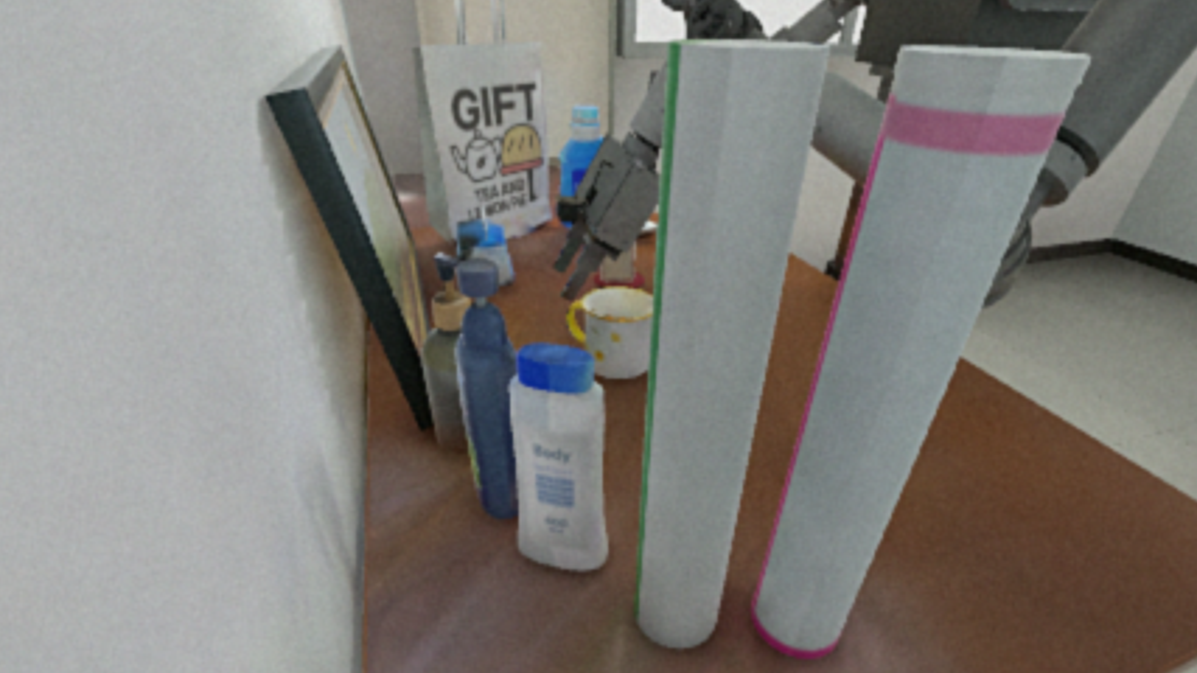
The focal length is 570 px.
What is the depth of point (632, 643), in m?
0.431
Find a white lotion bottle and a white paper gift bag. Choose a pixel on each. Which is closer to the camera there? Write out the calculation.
White lotion bottle: pixel (576, 444), depth ~ 40.4 cm
White paper gift bag: pixel (486, 164), depth ~ 105.9 cm
Compare the depths: 40.4 < 105.9
Closer: white lotion bottle
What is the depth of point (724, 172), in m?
0.236
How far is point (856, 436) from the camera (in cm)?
30.9
